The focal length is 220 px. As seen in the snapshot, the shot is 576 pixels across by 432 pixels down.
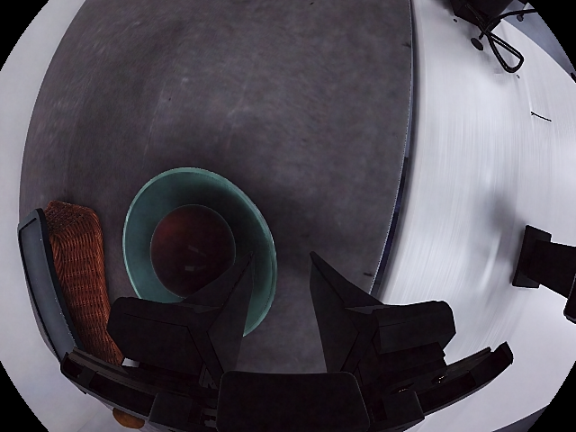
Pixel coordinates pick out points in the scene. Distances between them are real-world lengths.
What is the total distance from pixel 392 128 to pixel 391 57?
7.6 cm

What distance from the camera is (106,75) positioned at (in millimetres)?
195

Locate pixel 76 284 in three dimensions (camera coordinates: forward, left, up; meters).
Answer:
(0.174, 0.260, -0.084)

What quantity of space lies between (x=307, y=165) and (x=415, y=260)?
12.1 centimetres

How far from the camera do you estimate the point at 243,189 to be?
0.592ft

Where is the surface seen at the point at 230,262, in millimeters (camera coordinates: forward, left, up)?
(145, 39, -31)

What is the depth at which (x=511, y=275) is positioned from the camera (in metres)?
0.145

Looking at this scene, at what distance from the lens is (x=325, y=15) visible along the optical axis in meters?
0.157

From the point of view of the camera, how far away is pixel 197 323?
53 mm

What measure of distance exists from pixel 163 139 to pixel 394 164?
214 mm

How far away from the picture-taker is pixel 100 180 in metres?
0.203

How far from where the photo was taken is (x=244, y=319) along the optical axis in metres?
0.099

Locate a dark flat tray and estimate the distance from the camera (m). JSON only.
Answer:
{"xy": [43, 270], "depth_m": 0.150}

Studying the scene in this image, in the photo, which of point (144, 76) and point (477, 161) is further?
point (144, 76)

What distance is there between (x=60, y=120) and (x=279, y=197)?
42.4 cm

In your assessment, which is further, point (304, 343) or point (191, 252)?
point (304, 343)

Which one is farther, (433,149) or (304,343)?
(304,343)

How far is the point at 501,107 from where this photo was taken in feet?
0.445
